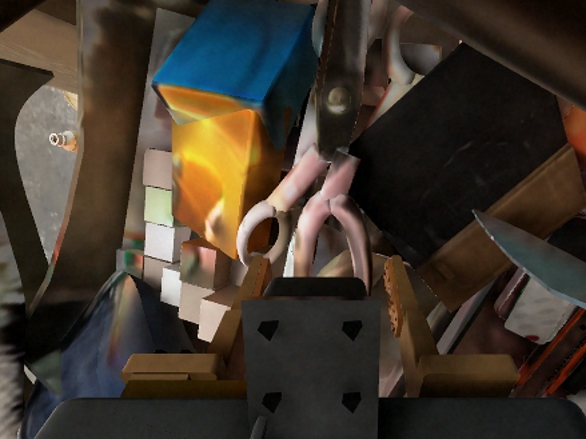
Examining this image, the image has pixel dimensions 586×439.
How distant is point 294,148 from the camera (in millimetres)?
177

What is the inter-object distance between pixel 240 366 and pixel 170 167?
0.459ft

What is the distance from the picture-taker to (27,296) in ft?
1.172

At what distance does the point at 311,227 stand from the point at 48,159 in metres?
1.382

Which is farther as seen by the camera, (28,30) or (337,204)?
(28,30)

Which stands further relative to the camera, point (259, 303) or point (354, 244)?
point (354, 244)

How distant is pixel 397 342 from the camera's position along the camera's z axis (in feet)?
0.658

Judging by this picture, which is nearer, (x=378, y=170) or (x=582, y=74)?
(x=582, y=74)

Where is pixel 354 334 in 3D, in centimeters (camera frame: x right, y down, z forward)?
(1.2, 2.2, 6.1)

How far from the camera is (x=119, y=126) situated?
0.216 meters

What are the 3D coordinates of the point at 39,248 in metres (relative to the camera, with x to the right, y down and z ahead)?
(-0.235, 0.029, 0.351)

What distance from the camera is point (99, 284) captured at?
257 mm

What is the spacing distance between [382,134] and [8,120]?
0.997ft

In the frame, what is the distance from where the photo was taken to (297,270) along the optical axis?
0.162 m

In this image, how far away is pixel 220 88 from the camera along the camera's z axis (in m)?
0.150

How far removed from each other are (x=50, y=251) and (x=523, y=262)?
152.7 cm

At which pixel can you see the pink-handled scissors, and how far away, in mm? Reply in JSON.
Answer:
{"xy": [331, 90], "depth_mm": 143}

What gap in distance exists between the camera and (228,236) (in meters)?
0.183
